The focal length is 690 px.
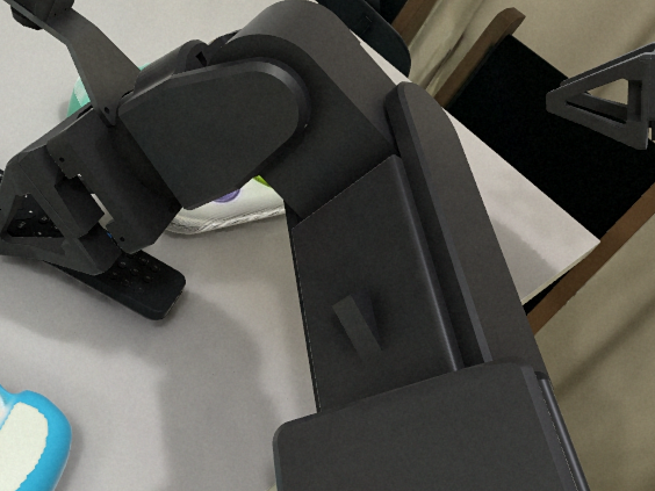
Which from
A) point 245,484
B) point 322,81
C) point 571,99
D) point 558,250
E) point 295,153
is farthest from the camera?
point 558,250

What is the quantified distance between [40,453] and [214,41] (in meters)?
0.200

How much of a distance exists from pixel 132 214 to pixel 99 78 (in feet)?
0.220

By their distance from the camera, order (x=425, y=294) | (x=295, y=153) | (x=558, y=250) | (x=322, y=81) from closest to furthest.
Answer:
(x=425, y=294) < (x=322, y=81) < (x=295, y=153) < (x=558, y=250)

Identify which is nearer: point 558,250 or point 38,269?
point 38,269

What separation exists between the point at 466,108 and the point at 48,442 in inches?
36.64

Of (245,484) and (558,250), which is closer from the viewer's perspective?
(245,484)

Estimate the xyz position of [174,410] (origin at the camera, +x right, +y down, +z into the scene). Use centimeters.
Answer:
(-7.9, 8.5, 36.1)

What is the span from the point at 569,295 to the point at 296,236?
828 mm

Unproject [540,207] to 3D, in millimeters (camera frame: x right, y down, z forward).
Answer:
(242, -44, 789)

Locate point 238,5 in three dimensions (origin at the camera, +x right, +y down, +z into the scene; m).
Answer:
(-0.106, -0.287, 0.809)

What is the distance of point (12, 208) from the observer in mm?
332

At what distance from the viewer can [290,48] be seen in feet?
0.897

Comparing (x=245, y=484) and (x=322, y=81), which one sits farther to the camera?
(x=245, y=484)

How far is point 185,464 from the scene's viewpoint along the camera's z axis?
0.341m

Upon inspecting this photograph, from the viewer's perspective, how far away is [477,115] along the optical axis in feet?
3.576

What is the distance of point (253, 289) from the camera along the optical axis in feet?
1.500

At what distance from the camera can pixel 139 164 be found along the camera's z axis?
12.63 inches

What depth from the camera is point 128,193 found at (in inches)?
12.53

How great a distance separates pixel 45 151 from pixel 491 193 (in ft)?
1.782

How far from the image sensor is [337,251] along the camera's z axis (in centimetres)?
28.1

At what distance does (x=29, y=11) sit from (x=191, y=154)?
0.335ft

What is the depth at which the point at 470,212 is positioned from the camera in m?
0.281
